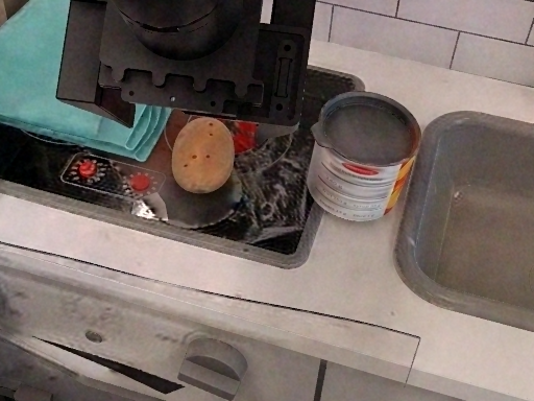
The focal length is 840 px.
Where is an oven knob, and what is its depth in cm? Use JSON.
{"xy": [207, 373], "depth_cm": 53.1}
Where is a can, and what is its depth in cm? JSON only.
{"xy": [362, 190], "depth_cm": 52.3}
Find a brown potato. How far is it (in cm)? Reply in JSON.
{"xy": [194, 151], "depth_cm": 53.4}
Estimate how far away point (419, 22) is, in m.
0.64
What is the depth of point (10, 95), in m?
0.59
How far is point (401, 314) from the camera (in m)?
0.50
